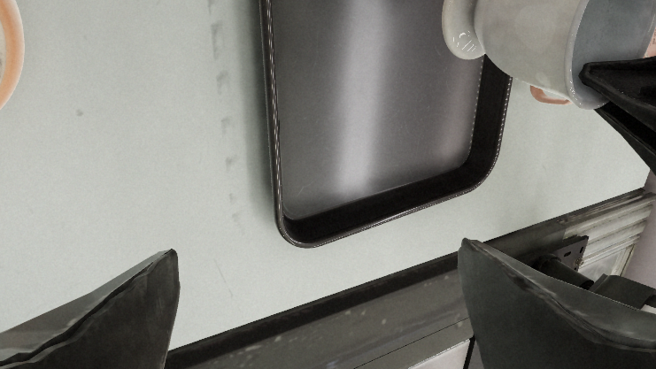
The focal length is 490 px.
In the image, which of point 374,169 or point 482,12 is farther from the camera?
point 374,169

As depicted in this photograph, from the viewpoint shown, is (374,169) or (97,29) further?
(374,169)

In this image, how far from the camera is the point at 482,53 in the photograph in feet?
1.116

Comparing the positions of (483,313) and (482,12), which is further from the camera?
(482,12)

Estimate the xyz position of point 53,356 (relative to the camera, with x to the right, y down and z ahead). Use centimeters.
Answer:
(-4.5, 2.8, 8.0)

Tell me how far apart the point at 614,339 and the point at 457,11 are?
27.1 centimetres

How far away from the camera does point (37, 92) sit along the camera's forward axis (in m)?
0.266

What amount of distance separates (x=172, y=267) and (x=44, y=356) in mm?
65

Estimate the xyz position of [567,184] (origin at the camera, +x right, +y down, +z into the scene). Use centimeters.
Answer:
(30.5, 0.0, 61.9)

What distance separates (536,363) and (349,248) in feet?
1.140

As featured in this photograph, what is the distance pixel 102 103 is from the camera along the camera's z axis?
0.936 feet

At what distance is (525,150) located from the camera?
0.539 meters

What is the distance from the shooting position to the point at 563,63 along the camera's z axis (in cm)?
24.6

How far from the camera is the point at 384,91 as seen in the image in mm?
394

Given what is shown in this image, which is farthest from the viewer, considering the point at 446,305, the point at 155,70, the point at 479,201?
the point at 446,305

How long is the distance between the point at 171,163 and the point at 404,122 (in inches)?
7.80

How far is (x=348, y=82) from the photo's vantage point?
0.371m

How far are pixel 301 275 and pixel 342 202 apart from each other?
0.245 ft

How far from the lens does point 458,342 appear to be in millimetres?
621

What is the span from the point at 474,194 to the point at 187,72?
33.5 centimetres

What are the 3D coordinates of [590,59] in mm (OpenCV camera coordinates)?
(162, -77, 299)

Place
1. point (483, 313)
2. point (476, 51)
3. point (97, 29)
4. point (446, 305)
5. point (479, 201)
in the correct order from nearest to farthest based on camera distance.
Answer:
point (483, 313), point (97, 29), point (476, 51), point (479, 201), point (446, 305)

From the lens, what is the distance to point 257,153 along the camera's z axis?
0.355 metres
